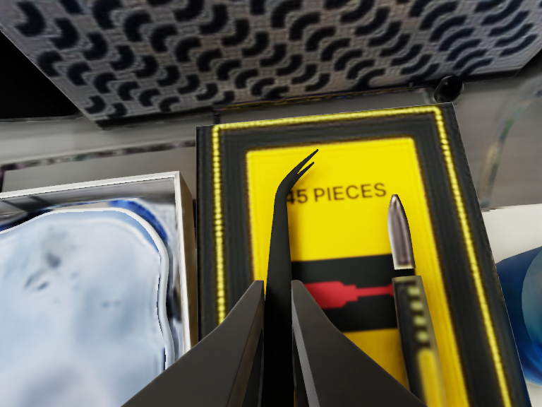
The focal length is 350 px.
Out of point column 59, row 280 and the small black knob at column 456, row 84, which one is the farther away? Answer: small black knob at column 456, row 84
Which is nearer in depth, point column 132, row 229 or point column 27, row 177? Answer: point column 132, row 229
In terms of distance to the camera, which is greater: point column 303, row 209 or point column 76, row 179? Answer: point column 76, row 179
